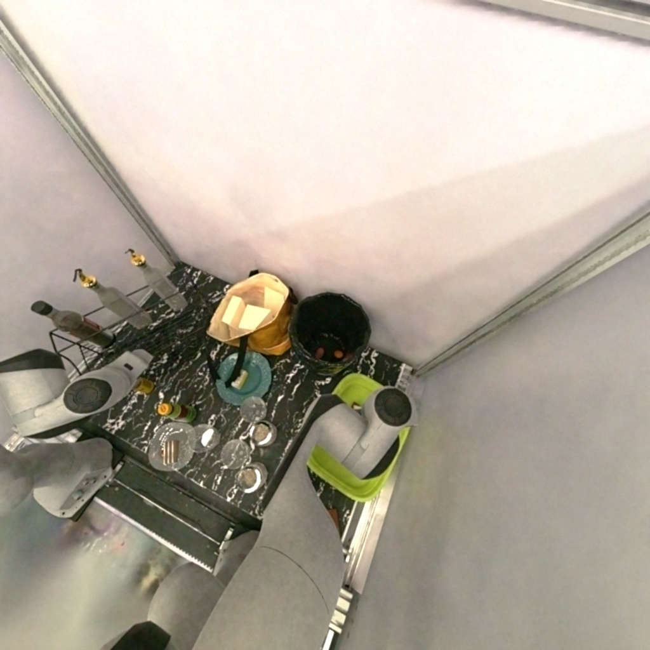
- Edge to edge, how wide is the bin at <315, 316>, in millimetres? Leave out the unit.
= 261
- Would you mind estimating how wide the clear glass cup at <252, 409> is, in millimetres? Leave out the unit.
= 90
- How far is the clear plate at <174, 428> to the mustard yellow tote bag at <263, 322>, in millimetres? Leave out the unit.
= 483
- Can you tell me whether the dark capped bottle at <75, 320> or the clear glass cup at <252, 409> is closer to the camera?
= dark capped bottle
